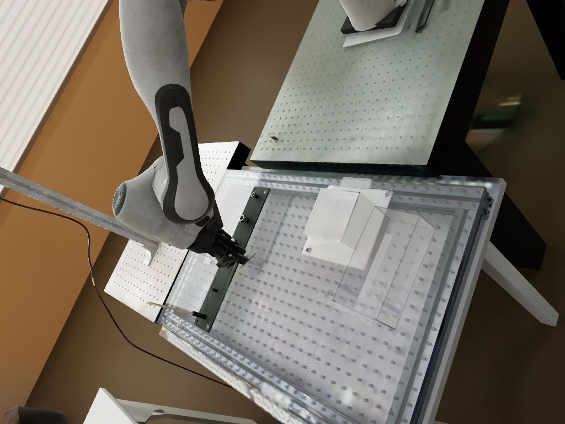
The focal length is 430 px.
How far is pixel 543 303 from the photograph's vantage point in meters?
1.16

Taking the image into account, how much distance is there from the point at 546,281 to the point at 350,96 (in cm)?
84.7

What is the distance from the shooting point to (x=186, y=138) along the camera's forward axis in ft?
2.49

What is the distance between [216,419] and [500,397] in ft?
3.25

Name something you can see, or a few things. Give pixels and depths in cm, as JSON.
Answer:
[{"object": "black plate", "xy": [223, 275], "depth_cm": 112.6}, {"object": "clear container", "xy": [376, 297], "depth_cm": 79.8}]

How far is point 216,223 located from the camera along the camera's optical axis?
917 mm

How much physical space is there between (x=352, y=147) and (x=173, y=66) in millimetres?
432

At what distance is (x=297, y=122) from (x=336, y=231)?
377 millimetres

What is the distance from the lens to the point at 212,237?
38.07 inches

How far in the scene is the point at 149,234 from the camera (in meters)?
0.89

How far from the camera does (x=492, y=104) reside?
5.602 ft

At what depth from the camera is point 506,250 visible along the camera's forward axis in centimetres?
129.1

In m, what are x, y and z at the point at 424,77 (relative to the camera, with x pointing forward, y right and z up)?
(0.920, 0.301, 0.285)

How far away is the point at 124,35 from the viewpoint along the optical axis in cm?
71.6

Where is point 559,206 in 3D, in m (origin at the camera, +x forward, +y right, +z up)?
(1.386, 0.884, 0.017)

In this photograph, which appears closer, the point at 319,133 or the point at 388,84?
the point at 388,84

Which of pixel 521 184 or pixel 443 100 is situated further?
pixel 521 184

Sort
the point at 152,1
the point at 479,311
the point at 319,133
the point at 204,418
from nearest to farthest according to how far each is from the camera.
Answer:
the point at 152,1, the point at 319,133, the point at 479,311, the point at 204,418
